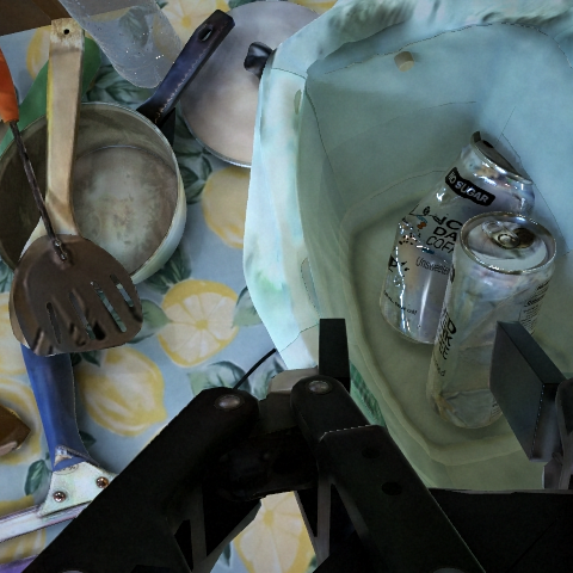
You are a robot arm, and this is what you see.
required lateral move for the cream utensil @ (68, 86): left
sideways move to the window squeegee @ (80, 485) (m): 0.217 left
alignment offset from the gripper axis to point (534, 68) (m): 0.073 right, 0.077 up
end effector proximity winner point (306, 121) vs the orange handled spatula @ (51, 275): point (306, 121)
wrist-cam fingertip alignment to point (326, 91) (m): 0.025 left, 0.066 up
